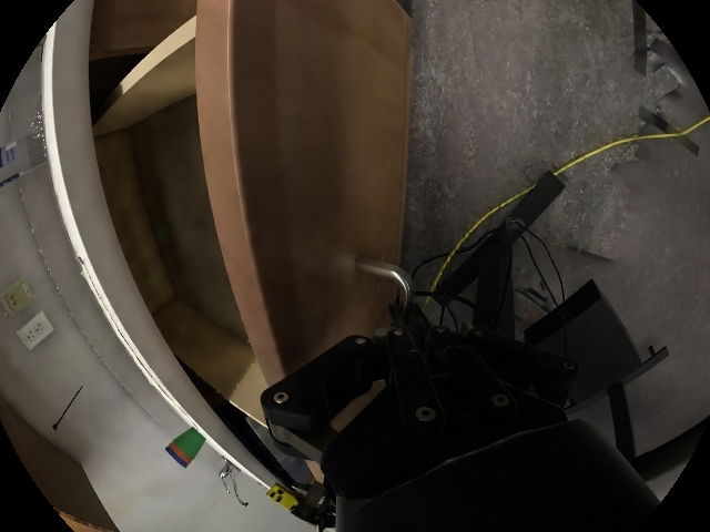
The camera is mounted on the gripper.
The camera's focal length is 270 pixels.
Prompt: What's the range from the camera to the green cup at pixel (182, 442)? Tell me briefly.
Response: It's about 48.0 cm away.

Prompt: What's the range from the camera to the point at (211, 151)? Tell me briefly.
Response: It's about 6.6 cm away.

Prompt: What's the range from the camera to the point at (298, 347)? Tell me briefly.
Response: It's about 11.8 cm away.

Prompt: What's the range from the camera to the point at (545, 293)? Tell me briefly.
Response: It's about 81.8 cm away.

